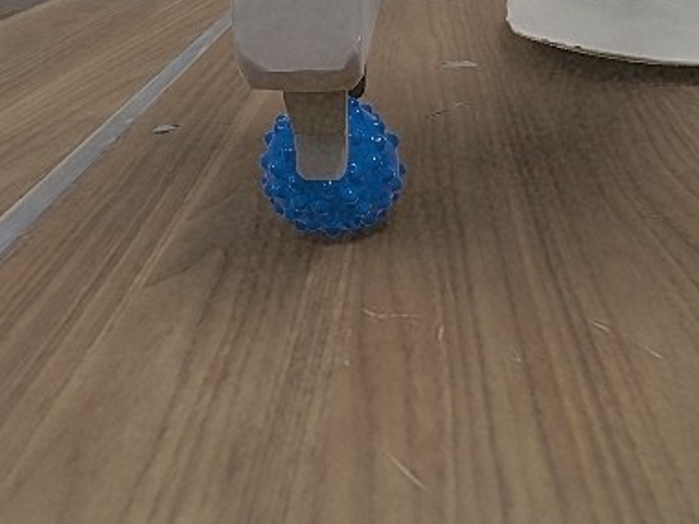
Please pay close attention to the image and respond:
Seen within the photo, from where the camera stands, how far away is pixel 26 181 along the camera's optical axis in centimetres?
36.9

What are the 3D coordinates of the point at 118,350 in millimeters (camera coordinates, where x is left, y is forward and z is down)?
(79, 249, 30)

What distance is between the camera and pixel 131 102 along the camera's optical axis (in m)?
0.482

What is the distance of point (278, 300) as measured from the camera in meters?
0.278

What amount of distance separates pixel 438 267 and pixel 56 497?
16.5 cm

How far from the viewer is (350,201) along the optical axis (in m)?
0.297

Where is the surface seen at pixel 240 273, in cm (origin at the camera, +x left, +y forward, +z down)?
(4.4, 29.4, 0.4)

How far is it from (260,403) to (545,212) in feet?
0.564

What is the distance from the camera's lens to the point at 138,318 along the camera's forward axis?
10.43 inches

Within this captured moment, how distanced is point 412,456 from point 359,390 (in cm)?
3.0

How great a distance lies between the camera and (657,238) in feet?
1.060

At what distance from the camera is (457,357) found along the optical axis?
9.91 inches

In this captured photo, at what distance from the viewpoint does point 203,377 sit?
0.782 feet

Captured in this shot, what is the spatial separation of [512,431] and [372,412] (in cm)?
3.9

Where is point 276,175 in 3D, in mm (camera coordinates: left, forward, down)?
(31, 303, -36)

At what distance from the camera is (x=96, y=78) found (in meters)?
0.534
